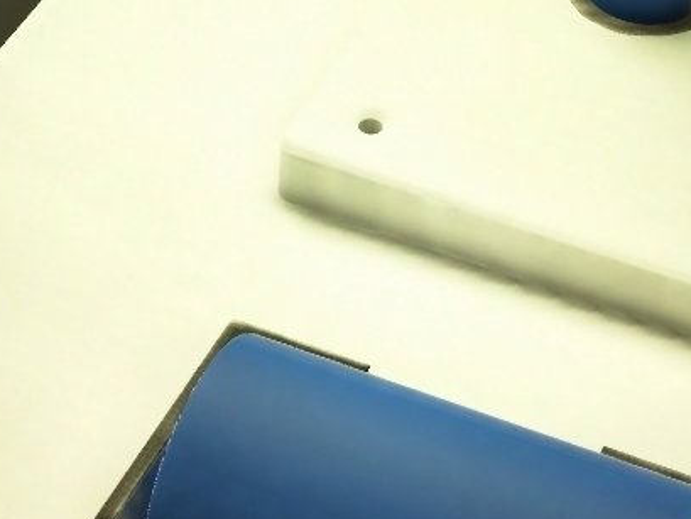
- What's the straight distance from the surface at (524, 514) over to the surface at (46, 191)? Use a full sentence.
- The Euclidean distance from the surface at (524, 514) to the surface at (46, 191) measures 10.9 cm.
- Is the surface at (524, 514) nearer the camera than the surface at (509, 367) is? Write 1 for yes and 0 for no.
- 1
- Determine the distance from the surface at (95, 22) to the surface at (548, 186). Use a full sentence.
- The segment joining the surface at (95, 22) and the surface at (548, 186) has a length of 7.7 cm.
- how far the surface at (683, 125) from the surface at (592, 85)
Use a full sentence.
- The surface at (592, 85) lies at a distance from the surface at (683, 125) of about 1.5 cm.
